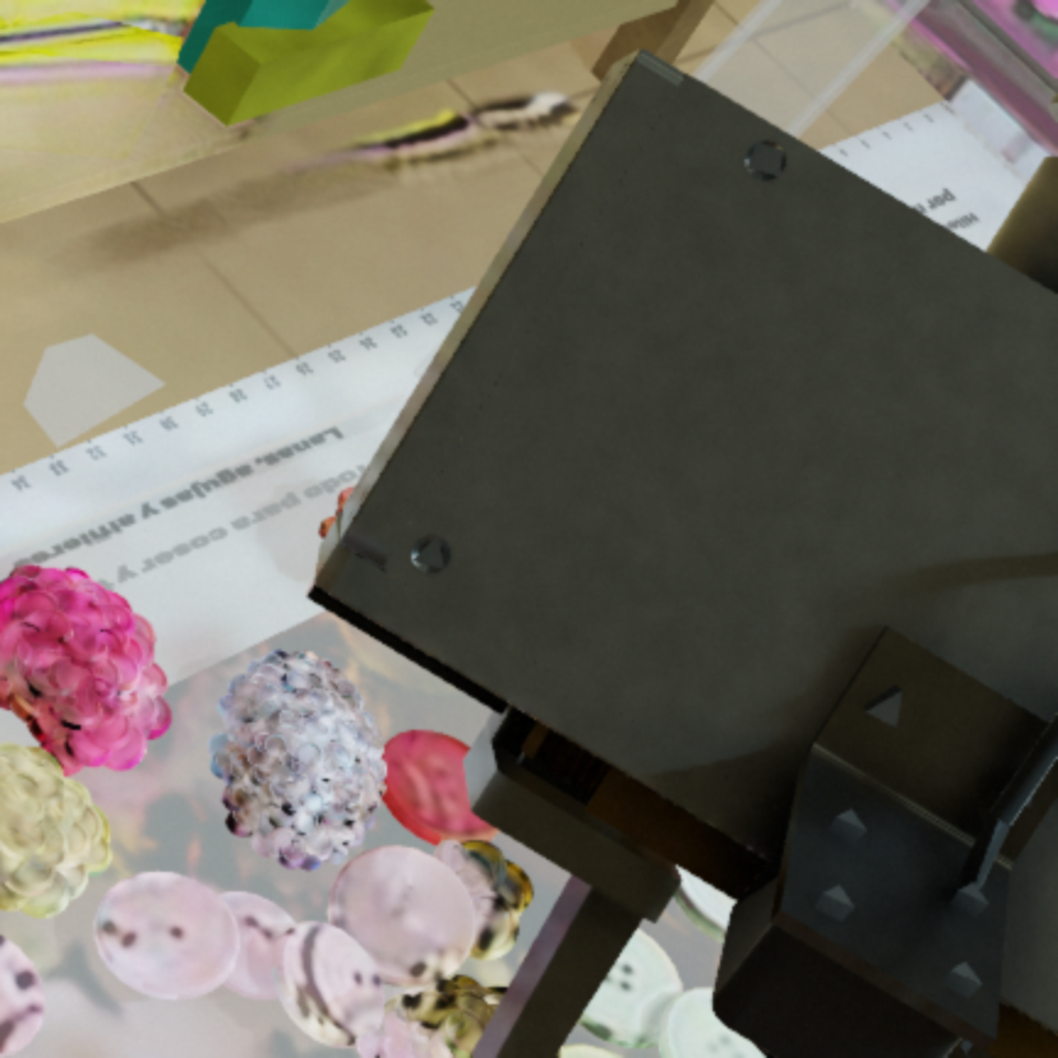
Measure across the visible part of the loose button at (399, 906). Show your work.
Real size ≈ 2.5 cm
Endpoints: (356, 857), (455, 969)
Size in the image = √((455 − 356)² + (969 − 857)²) = 149 px
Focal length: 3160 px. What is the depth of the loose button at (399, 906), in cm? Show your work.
Depth = focal length × real size ÷ size in the image = 3160 × 2.5 ÷ 149 = 53.0 cm
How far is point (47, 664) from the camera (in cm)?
53.2
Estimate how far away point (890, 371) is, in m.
0.37
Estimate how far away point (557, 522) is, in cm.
37.1
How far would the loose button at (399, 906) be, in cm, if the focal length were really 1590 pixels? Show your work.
Depth = focal length × real size ÷ size in the image = 1590 × 2.5 ÷ 149 = 26.7 cm
